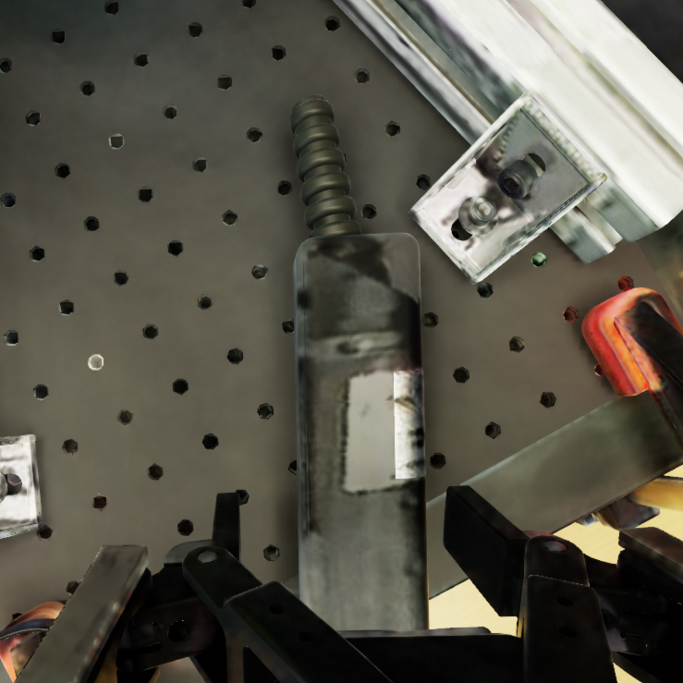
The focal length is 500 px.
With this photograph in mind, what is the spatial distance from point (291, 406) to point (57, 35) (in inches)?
7.25

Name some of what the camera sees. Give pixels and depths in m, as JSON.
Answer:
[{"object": "dark grey block", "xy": [356, 439], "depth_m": 0.172}]

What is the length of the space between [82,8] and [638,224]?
22.9 centimetres

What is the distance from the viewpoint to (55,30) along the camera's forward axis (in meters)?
0.21

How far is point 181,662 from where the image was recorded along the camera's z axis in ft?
0.60

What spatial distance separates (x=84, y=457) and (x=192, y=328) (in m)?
0.07

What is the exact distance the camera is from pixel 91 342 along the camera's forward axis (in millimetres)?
187

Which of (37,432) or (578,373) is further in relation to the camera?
(578,373)

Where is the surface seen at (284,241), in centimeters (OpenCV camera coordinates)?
(-2.7, -3.9, 20.9)

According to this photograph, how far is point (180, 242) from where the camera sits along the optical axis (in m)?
0.20

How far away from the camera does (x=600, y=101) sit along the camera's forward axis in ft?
0.64

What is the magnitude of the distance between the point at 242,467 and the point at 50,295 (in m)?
0.10

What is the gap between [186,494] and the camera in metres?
0.18

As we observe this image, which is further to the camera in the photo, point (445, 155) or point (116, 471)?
point (445, 155)

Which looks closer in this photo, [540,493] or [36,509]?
[36,509]

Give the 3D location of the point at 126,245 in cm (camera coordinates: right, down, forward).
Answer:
(-9.0, -3.8, 19.6)

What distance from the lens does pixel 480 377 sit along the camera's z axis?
0.703ft

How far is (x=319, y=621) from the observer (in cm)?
8.1
